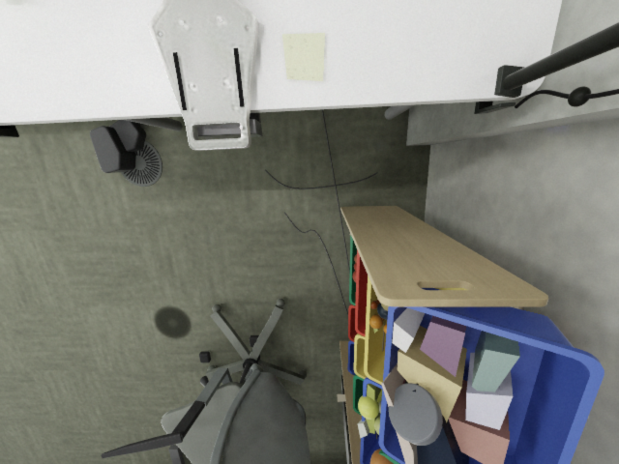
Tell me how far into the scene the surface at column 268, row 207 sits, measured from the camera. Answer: 1290 millimetres
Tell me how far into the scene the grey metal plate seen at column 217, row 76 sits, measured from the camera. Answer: 449 millimetres
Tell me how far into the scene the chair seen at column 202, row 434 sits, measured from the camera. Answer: 1136 millimetres
